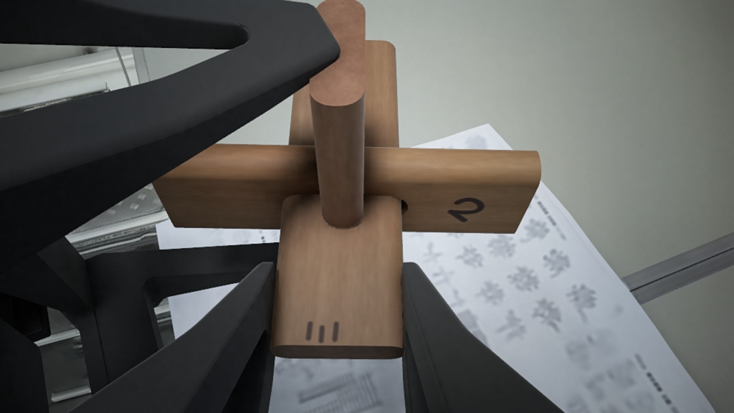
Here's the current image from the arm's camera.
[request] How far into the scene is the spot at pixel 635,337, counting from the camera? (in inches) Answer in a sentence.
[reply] Along the camera's viewing axis, the spot at pixel 635,337 is 13.5 in out.
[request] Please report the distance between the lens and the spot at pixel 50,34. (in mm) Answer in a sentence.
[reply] From the lens, the spot at pixel 50,34 is about 96 mm away.
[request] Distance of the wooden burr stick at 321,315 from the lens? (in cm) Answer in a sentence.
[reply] The wooden burr stick at 321,315 is at a depth of 11.6 cm.
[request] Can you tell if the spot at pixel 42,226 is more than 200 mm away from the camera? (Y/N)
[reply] N.
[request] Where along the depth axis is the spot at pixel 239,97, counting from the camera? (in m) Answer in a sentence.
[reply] From where the picture was taken, the spot at pixel 239,97 is about 0.086 m away.
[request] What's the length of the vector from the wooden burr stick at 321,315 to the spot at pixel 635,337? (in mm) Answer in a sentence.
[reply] A straight line from the wooden burr stick at 321,315 to the spot at pixel 635,337 would be 293 mm long.
